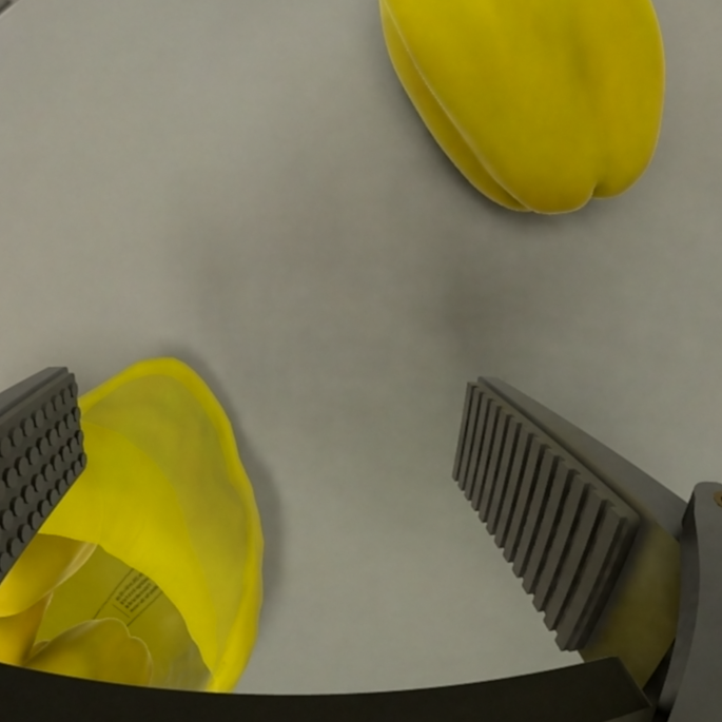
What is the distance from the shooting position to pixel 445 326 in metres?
0.168

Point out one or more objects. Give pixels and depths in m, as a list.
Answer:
- yellow pepper [531, 32]: 0.082 m

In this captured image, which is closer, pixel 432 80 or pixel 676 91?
pixel 432 80

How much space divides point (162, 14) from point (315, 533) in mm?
226

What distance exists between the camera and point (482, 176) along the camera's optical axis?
13.1cm

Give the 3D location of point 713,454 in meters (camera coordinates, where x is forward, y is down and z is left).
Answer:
(0.167, 0.034, -0.155)

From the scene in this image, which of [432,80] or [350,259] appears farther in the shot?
[350,259]

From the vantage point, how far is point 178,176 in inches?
6.39

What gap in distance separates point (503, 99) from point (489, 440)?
7.5 centimetres

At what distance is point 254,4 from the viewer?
0.144 meters

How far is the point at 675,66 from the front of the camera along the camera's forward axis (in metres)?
0.135

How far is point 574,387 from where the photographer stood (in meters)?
0.168

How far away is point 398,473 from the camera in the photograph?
18.2 centimetres

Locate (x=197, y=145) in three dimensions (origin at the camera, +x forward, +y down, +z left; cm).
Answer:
(15.9, -8.2, 5.8)

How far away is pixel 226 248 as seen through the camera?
167 millimetres

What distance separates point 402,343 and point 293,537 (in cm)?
9.5

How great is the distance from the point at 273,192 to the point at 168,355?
2.98 inches
